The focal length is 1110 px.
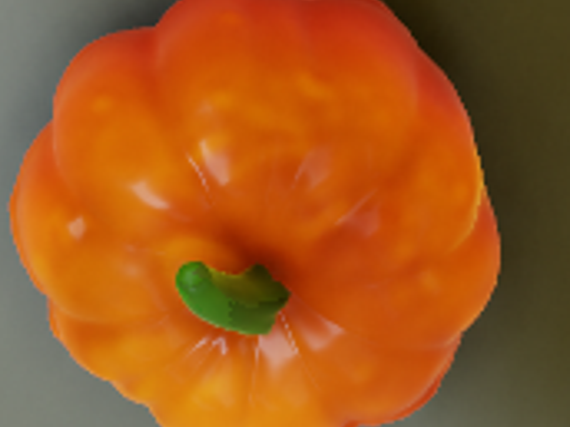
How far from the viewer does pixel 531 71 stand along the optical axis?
0.668 ft

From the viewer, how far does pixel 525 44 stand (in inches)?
7.93

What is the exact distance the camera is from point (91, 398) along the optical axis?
8.96 inches

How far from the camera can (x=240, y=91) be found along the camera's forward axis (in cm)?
15.9

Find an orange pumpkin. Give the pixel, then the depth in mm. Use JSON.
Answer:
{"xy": [276, 216], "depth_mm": 165}

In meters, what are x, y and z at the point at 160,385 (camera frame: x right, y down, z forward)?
(-0.020, 0.028, 0.179)

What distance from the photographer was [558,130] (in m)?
0.21

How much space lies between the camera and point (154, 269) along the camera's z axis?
0.546 feet

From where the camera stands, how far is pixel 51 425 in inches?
9.05

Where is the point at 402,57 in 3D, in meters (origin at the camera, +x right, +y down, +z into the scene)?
(0.018, -0.025, 0.176)

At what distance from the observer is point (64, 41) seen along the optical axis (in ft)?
0.65

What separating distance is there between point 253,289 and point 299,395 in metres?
0.02

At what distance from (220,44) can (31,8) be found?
4.8 centimetres
